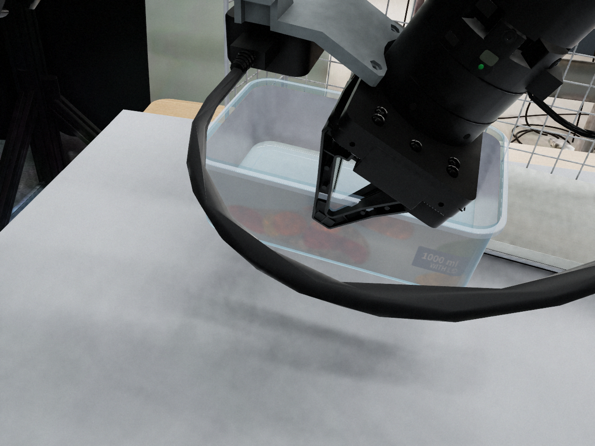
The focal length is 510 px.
distance from camera to the surface at (492, 190)?
A) 0.23 meters B) 0.48 meters C) 0.33 meters D) 0.16 meters
C
The surface at (121, 59) — depth?
A) 1.38 meters B) 0.57 meters C) 0.89 meters
A
distance from the surface at (32, 80) to the surface at (111, 106)?
A) 1.91 meters B) 0.92 meters C) 0.21 meters D) 0.44 meters
C
Compute the norm of the vector from the surface at (333, 143) to the surface at (121, 59).
A) 1.30 meters B) 0.64 meters C) 0.45 meters D) 0.91 meters
A
Is it the surface at (257, 76) or the surface at (32, 80) that's farther from the camera?
A) the surface at (257, 76) B) the surface at (32, 80)
B
